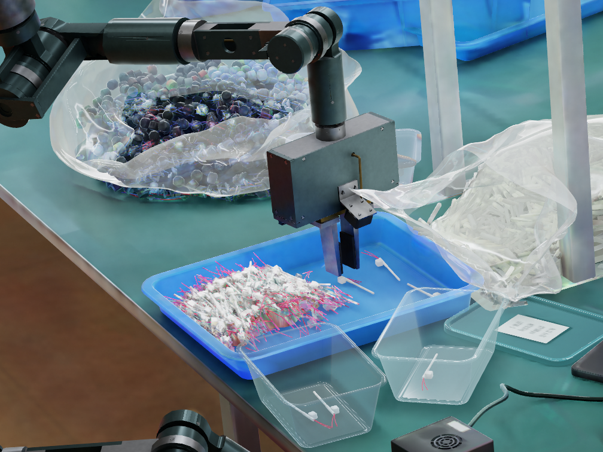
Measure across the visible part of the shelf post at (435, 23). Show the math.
Real size ~ 3.9 cm
Opposite edges: (421, 24), (453, 22)
Apparent size = sqrt((453 - 421)**2 + (24 - 22)**2) = 32 px
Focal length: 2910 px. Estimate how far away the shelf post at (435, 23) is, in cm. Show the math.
Depth = focal length * real size / apparent size = 2910 * 3.9 / 32 = 354.7 cm
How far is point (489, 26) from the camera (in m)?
3.979
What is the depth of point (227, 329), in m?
3.195
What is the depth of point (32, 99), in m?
3.253
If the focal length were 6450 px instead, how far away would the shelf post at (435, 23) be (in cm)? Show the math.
Depth = focal length * real size / apparent size = 6450 * 3.9 / 32 = 786.1 cm
